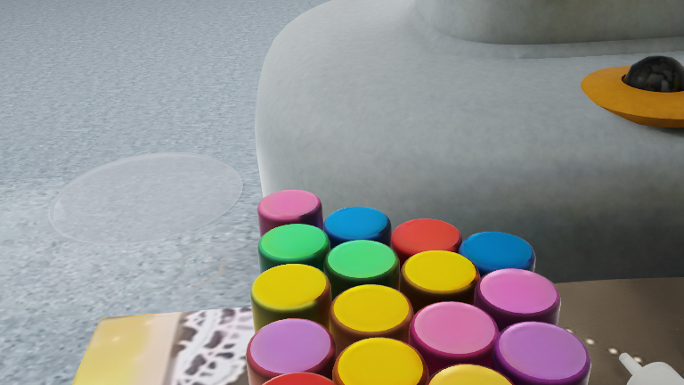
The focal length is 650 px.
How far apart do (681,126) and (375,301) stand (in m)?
0.338

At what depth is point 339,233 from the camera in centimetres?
15.4

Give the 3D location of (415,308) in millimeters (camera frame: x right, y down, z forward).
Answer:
(15, 24, 134)

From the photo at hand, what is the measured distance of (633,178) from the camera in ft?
1.287

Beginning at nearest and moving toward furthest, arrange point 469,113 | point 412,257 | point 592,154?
point 412,257
point 592,154
point 469,113

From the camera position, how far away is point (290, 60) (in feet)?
1.851

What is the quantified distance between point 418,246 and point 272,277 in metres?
0.034

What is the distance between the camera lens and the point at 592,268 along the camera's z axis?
41.0 centimetres

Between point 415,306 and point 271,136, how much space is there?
1.280 ft

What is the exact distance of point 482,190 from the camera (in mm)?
401

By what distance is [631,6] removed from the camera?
1.594ft

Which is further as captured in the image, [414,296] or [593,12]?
[593,12]

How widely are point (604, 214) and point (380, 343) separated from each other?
12.50 inches

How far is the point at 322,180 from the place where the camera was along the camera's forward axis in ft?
1.486

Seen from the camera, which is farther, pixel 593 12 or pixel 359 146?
pixel 593 12

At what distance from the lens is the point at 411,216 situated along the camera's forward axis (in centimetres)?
41.9

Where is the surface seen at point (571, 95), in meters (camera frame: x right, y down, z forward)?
(0.152, -0.064, 0.430)
